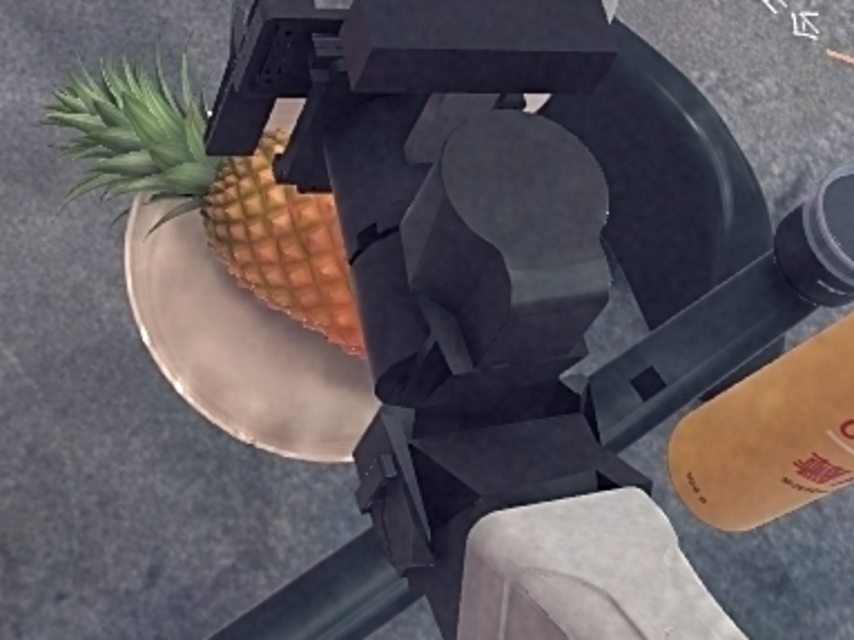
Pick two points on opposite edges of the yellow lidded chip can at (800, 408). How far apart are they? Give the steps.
Physical size ~ 6.4 cm
Edge pixels: (771, 361), (847, 484)
Size in the image = sqrt((847 - 771)**2 + (484 - 361)**2) = 145 px
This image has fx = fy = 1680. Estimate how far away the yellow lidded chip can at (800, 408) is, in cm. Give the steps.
Depth = focal length * physical size / size in the image = 1680 * 6.4 / 145 = 74.2 cm
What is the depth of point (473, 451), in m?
0.556
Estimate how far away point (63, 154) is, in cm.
83.1
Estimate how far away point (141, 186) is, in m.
0.792
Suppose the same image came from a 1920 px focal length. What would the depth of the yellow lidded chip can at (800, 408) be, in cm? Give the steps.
Depth = focal length * physical size / size in the image = 1920 * 6.4 / 145 = 84.7 cm
